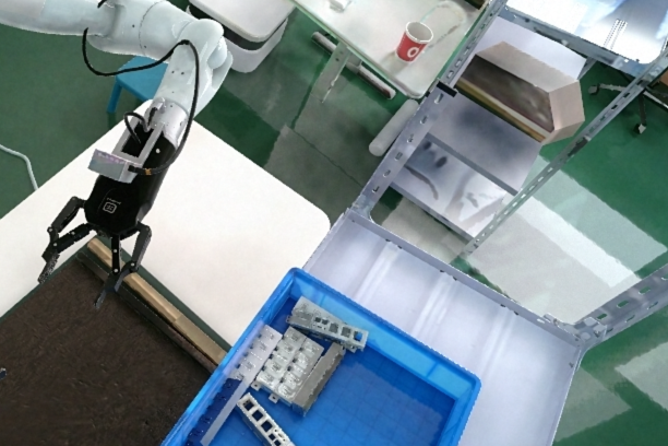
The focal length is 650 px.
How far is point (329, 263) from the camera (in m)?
1.22
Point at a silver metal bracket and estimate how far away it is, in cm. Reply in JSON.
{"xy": [205, 430], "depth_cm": 94.9}
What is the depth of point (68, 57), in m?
2.65
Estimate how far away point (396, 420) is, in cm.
102.7
